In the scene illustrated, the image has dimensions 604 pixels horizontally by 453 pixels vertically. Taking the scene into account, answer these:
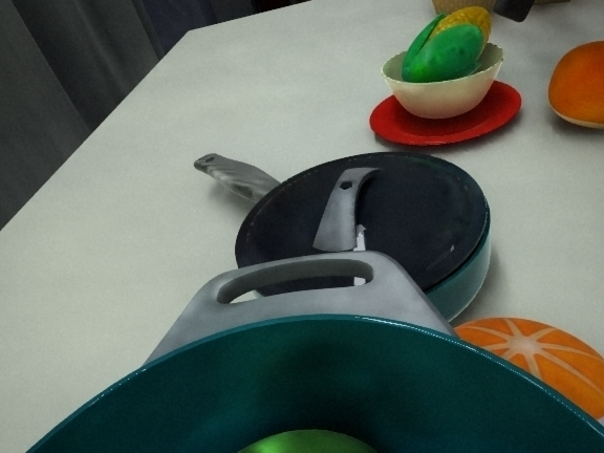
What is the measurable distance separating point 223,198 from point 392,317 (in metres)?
0.23

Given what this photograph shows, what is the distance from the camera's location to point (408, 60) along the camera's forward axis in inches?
11.47

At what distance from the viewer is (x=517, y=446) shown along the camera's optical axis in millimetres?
81

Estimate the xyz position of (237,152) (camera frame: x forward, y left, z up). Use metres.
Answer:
(0.361, 0.051, 0.059)

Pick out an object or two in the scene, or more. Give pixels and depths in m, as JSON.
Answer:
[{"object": "orange rounded toy food", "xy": [599, 71], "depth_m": 0.235}, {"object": "cream bowl", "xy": [474, 89], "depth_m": 0.278}]

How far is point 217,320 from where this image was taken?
9.8 centimetres

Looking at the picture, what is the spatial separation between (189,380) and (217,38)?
2.299 ft

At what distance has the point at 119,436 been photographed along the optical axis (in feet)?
0.31

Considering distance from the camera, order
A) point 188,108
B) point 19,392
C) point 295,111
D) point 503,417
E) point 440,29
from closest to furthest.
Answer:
point 503,417 → point 19,392 → point 440,29 → point 295,111 → point 188,108

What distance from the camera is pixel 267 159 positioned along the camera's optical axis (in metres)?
0.34

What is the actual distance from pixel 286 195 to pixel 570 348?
0.14m

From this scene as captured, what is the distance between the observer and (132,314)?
23.8 centimetres

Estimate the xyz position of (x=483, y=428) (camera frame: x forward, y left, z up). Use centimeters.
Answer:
(8.7, -3.6, -4.0)

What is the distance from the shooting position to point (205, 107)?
466mm

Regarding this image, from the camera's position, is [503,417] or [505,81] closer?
[503,417]

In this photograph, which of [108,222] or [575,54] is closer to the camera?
[575,54]

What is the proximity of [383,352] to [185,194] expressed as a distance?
0.26 meters

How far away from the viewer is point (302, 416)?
0.365ft
